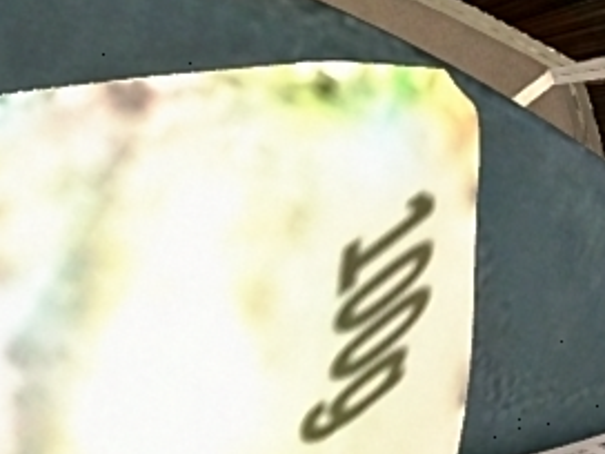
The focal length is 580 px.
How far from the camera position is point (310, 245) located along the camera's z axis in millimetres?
74

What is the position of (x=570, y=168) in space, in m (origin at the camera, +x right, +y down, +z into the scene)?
(0.119, -0.024, 0.239)

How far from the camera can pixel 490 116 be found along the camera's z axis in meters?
0.222

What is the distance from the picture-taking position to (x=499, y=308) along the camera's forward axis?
234 millimetres

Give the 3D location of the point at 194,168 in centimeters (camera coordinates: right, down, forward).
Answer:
(-1.4, -0.8, 7.7)

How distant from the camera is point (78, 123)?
76 mm

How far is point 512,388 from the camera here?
0.243 meters

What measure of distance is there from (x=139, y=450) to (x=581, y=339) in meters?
0.243

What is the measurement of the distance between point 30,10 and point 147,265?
0.137 m

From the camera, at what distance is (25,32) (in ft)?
0.539

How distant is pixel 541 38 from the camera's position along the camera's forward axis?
979mm

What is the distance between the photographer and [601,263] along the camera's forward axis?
0.827 ft

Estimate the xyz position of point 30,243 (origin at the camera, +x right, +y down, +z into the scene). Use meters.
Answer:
(-0.035, 0.002, 0.070)

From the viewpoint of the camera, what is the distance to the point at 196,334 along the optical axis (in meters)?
0.070

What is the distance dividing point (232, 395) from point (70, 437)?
0.070 feet

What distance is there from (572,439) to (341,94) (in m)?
0.256
